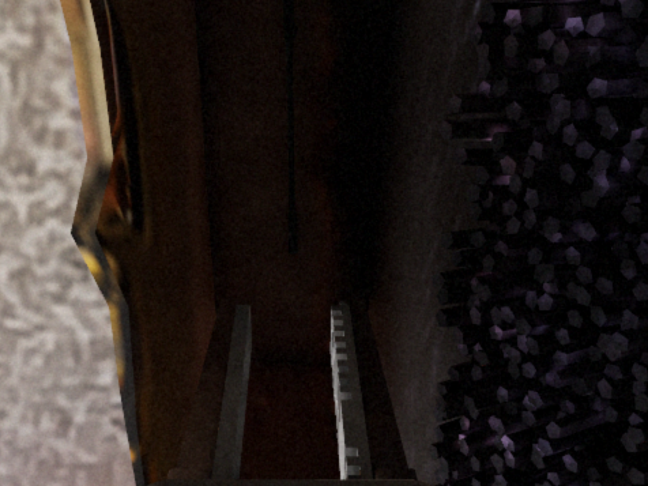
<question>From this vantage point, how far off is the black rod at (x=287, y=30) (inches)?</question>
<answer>10.6 inches.</answer>
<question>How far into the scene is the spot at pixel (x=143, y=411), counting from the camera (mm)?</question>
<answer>162 millimetres.</answer>
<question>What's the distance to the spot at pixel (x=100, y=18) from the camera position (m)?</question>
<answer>0.132 metres.</answer>
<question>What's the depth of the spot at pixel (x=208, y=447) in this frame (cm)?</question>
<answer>11.0 centimetres.</answer>
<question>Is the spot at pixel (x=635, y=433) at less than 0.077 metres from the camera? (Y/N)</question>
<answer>N.</answer>
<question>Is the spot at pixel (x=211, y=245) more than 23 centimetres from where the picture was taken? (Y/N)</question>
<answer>Y.</answer>
